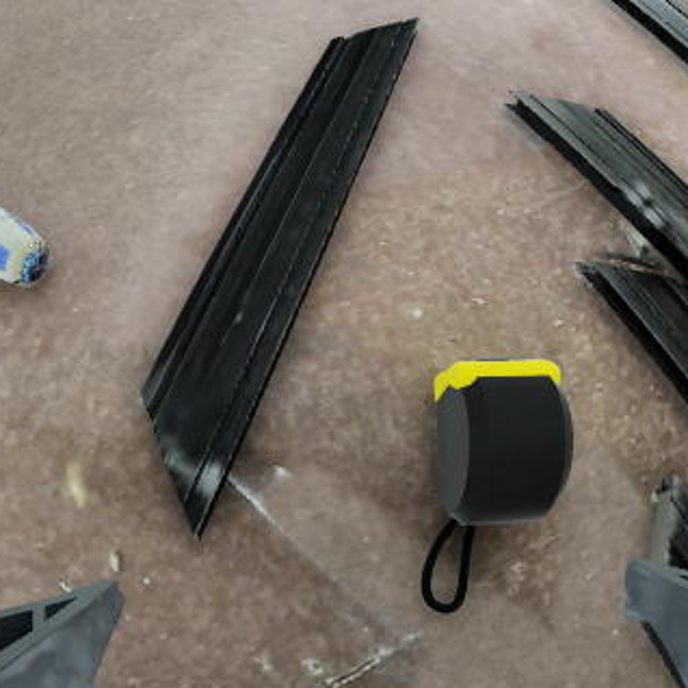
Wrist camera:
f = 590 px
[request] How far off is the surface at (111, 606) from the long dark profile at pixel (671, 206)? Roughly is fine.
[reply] 30 cm
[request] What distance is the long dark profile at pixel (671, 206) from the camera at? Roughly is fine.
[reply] 27 cm
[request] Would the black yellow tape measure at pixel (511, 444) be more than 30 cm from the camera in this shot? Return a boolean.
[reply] false
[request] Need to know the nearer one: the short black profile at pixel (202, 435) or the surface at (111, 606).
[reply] the surface at (111, 606)
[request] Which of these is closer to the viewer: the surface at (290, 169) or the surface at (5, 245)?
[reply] the surface at (5, 245)
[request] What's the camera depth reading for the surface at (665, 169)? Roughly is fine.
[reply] 28 cm
